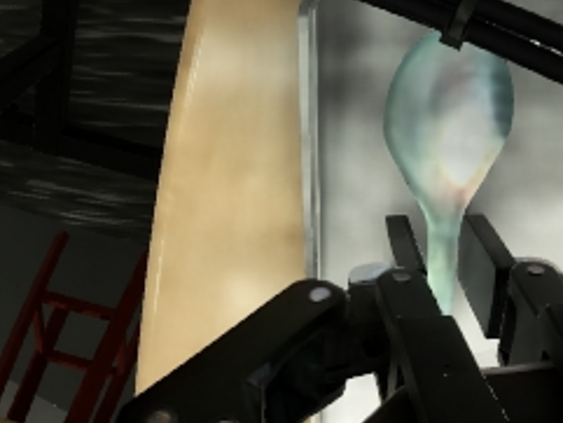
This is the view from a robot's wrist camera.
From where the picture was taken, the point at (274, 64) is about 5.6 in away.
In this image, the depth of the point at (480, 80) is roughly 5.2 in.
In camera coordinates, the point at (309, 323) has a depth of 4.2 in.
